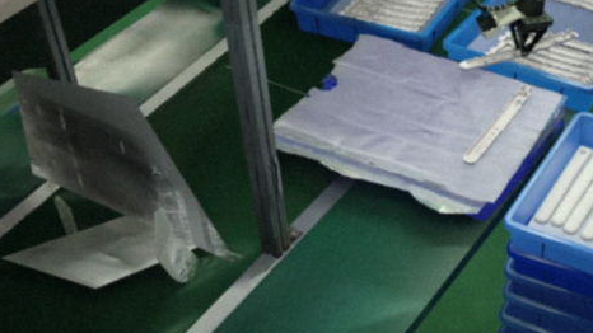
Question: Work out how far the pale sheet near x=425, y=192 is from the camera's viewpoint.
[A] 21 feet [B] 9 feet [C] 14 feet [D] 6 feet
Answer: D

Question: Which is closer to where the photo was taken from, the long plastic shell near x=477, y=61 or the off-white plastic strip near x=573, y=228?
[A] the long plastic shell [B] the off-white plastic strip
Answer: B

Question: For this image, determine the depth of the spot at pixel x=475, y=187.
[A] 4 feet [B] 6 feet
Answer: B

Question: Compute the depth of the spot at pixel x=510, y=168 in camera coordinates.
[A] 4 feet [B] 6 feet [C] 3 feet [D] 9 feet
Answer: B

